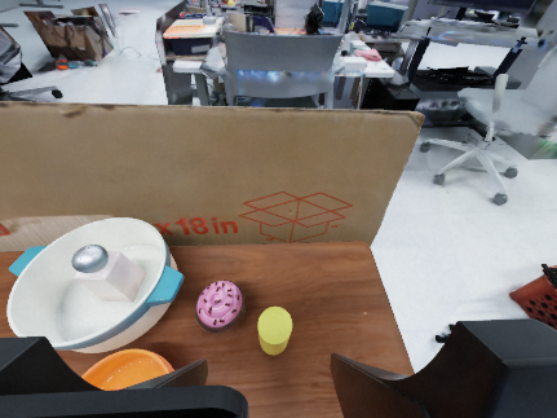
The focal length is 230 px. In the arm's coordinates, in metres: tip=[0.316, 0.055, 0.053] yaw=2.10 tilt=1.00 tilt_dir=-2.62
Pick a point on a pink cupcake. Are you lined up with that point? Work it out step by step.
Pink cupcake: at (219, 312)
Where the gripper would land if it went straight down: (269, 376)
Error right in the image ≈ -0.047 m
Error up in the image ≈ 0.046 m
Image right, in the arm's axes = (cos(yaw), sin(yaw)) = (cos(2.10), sin(2.10)) = (-0.505, 0.863)
Image up, in the arm's axes = (-sin(yaw), cos(yaw)) = (-0.863, -0.505)
Move = error right · image right + error up · image up = -0.047 · (-0.505, 0.863) + 0.046 · (-0.863, -0.505) = (-0.016, -0.064) m
Target = tip + move = (0.316, 0.055) + (-0.016, -0.064) = (0.300, -0.009) m
Length of the move = √((-0.016)² + (-0.064)²) = 0.066 m
Lined up (within 0.02 m)? 0.066 ≥ 0.02, so no
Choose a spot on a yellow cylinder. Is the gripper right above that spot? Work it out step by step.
Yellow cylinder: at (273, 325)
Where the gripper would land if it went straight down: (269, 376)
Error right in the image ≈ 0.003 m
Error up in the image ≈ 0.032 m
Image right, in the arm's axes = (cos(yaw), sin(yaw)) = (cos(2.10), sin(2.10)) = (-0.505, 0.863)
Image up, in the arm's axes = (-sin(yaw), cos(yaw)) = (-0.863, -0.505)
Move = error right · image right + error up · image up = 0.003 · (-0.505, 0.863) + 0.032 · (-0.863, -0.505) = (-0.029, -0.014) m
Target = tip + move = (0.316, 0.055) + (-0.029, -0.014) = (0.287, 0.041) m
Length of the move = √((-0.029)² + (-0.014)²) = 0.032 m
Lined up (within 0.02 m)? 0.032 ≥ 0.02, so no
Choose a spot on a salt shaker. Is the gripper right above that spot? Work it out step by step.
Salt shaker: at (97, 271)
Where the gripper would land if it went straight down: (269, 376)
Error right in the image ≈ -0.161 m
Error up in the image ≈ 0.080 m
Image right, in the arm's axes = (cos(yaw), sin(yaw)) = (cos(2.10), sin(2.10)) = (-0.505, 0.863)
Image up, in the arm's axes = (-sin(yaw), cos(yaw)) = (-0.863, -0.505)
Move = error right · image right + error up · image up = -0.161 · (-0.505, 0.863) + 0.080 · (-0.863, -0.505) = (0.012, -0.179) m
Target = tip + move = (0.316, 0.055) + (0.012, -0.179) = (0.328, -0.124) m
Length of the move = √(0.012² + (-0.179)²) = 0.179 m
Lined up (within 0.02 m)? 0.179 ≥ 0.02, so no
